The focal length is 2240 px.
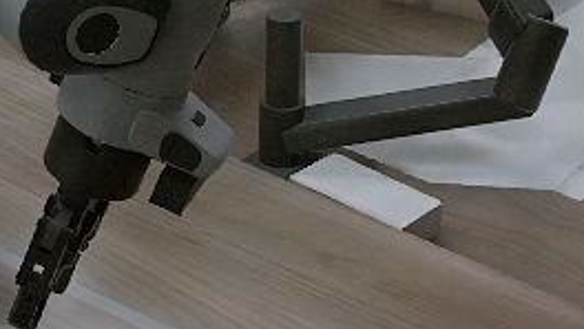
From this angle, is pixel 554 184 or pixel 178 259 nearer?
pixel 178 259

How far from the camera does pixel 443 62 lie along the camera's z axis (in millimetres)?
2377

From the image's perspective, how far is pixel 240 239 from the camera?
201.1 centimetres

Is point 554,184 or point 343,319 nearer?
point 343,319

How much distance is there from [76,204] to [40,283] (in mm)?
63

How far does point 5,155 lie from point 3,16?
61.7 cm

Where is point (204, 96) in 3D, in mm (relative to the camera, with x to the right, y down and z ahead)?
(-89, -70, 2311)

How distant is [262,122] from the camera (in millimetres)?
2171

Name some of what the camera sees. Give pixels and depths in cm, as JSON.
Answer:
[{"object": "white flat box", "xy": [370, 199], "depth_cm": 207.9}]

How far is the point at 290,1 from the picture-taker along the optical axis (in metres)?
2.499

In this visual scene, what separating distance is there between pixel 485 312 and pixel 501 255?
15.5 centimetres

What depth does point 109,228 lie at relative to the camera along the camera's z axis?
202.3 cm

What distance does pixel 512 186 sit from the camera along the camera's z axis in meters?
2.165

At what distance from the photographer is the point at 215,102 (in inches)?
90.55

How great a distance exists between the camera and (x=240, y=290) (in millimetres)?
1942

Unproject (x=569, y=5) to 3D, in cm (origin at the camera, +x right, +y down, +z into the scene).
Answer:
(31.0, -17.8, 250.3)

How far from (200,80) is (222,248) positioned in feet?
1.244

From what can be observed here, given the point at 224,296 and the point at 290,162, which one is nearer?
the point at 224,296
